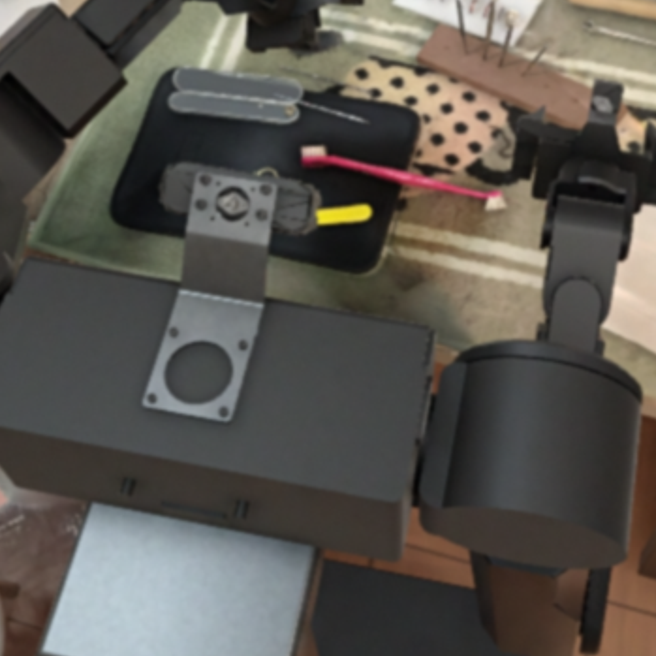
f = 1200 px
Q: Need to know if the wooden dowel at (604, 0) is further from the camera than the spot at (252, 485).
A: yes
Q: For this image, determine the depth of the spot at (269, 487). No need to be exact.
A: That's 0.7 metres.
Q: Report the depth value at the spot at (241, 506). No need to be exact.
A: It's 0.7 metres away.
